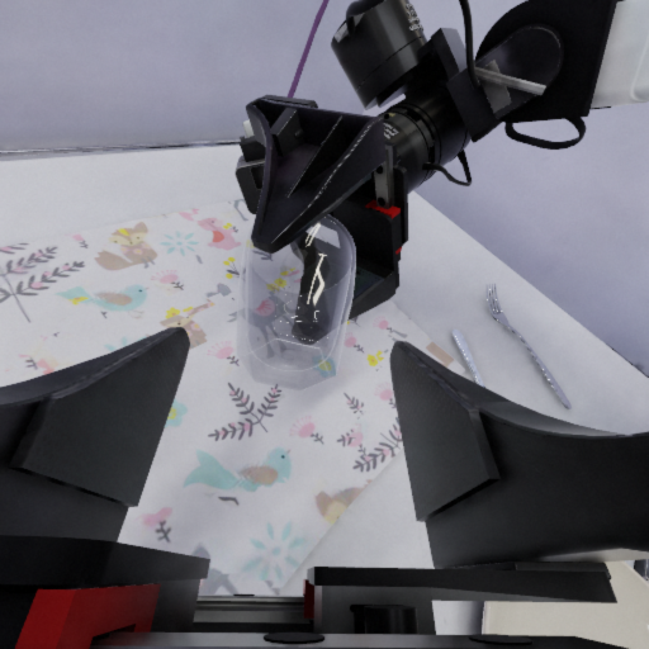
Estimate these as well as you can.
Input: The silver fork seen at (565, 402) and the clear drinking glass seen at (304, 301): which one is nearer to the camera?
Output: the clear drinking glass
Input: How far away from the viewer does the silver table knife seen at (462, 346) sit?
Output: 16.7 inches
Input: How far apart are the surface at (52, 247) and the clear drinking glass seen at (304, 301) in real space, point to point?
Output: 11.9 inches
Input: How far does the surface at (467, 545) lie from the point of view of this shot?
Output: 3.5 inches
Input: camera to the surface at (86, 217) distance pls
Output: 14.1 inches
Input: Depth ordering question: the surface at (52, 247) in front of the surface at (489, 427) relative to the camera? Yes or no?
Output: no
